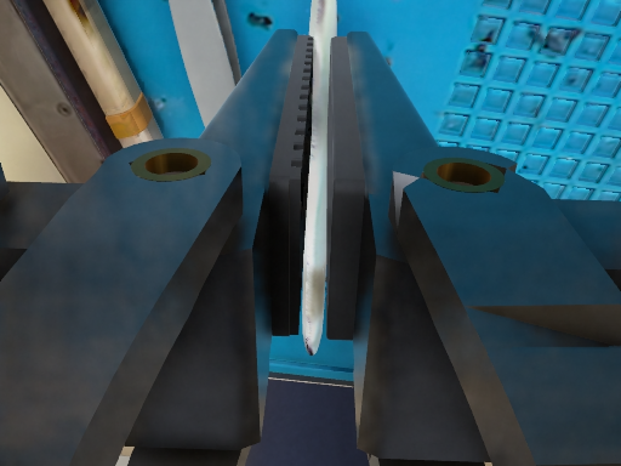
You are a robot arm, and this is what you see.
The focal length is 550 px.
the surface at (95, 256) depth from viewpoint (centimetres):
3
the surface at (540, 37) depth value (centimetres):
13
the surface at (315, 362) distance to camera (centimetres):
21
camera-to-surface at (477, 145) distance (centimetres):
14
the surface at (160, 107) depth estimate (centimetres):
14
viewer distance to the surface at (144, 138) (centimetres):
13
